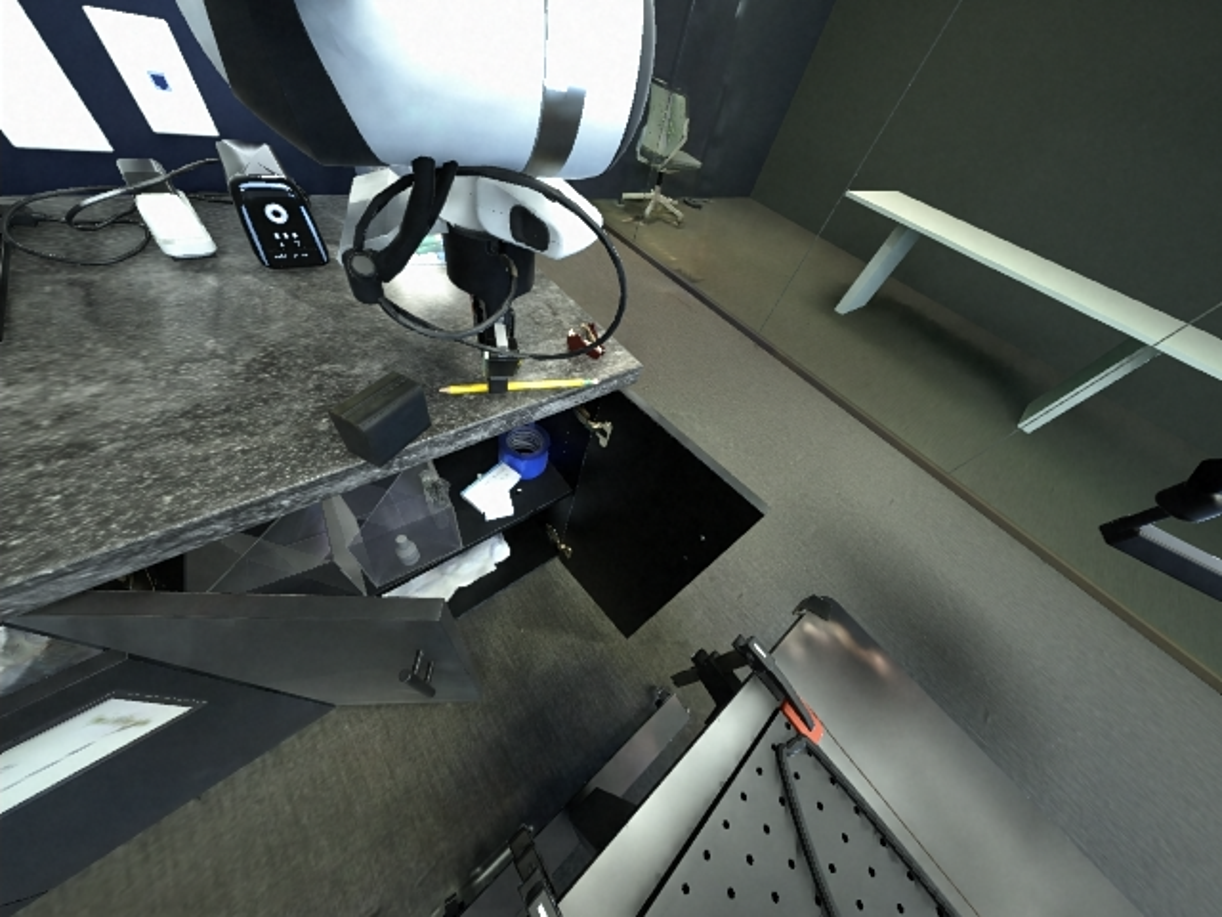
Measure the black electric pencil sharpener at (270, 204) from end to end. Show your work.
Actual span ~ 17.8 cm
Edges: (243, 141), (298, 269)
Span in pixels = sqrt((298 - 243)**2 + (269 - 141)**2) = 139 px
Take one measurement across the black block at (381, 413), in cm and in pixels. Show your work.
Actual span ~ 6.6 cm
Edges: (365, 388), (403, 448)
Span in pixels = sqrt((403 - 365)**2 + (448 - 388)**2) = 71 px
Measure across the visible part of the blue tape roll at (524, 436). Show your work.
Actual span ~ 10.3 cm
Edges: (498, 450), (547, 450)
Span in pixels = 547 - 498 = 49 px
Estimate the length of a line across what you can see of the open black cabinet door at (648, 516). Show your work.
Actual span ~ 30.5 cm
Edges: (588, 450), (700, 574)
Span in pixels = sqrt((700 - 588)**2 + (574 - 450)**2) = 167 px
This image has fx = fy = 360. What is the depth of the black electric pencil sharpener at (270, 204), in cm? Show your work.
Distance = focal length * actual span / span in pixels = 360 * 17.8 / 139 = 46.1 cm
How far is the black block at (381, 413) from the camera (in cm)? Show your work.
Distance = focal length * actual span / span in pixels = 360 * 6.6 / 71 = 33.5 cm
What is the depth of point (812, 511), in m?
1.606
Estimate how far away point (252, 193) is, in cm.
43.0
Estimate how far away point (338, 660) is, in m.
0.428
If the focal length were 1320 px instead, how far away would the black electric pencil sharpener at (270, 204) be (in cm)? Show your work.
Distance = focal length * actual span / span in pixels = 1320 * 17.8 / 139 = 169.0 cm
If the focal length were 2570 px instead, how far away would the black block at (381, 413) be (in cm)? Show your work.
Distance = focal length * actual span / span in pixels = 2570 * 6.6 / 71 = 238.9 cm
